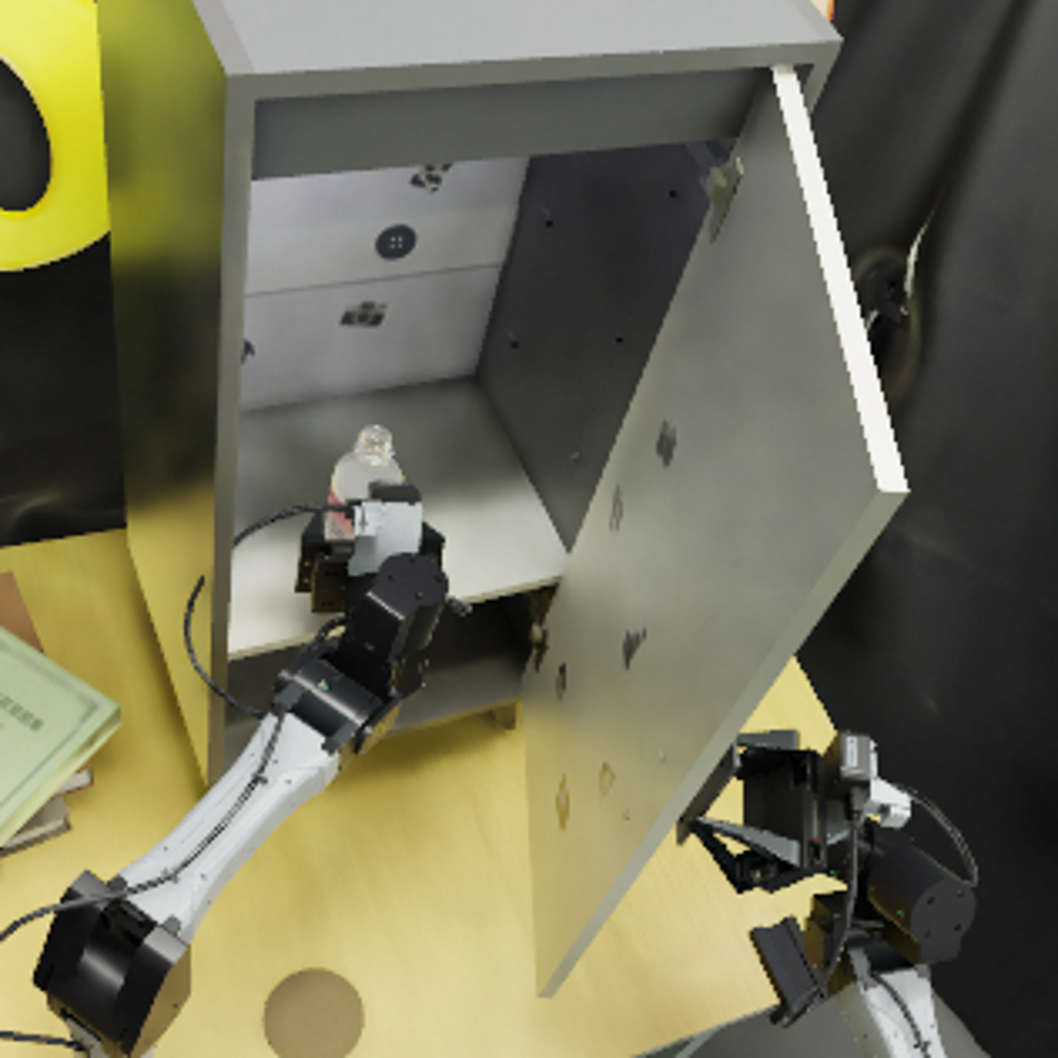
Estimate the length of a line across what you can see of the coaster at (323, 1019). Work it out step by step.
True span ≈ 10.0 cm
Edges: (264, 1017), (364, 1017)
Span in the image = 364 - 264 = 100 px
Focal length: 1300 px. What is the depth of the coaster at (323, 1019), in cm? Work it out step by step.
Distance from the camera = focal length * true span / span in the image = 1300 * 10.0 / 100 = 130.0 cm
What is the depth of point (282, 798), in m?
0.946
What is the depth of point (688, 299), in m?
0.962
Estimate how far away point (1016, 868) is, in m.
2.078
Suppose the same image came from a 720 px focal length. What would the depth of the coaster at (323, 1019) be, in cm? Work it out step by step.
Distance from the camera = focal length * true span / span in the image = 720 * 10.0 / 100 = 72.0 cm
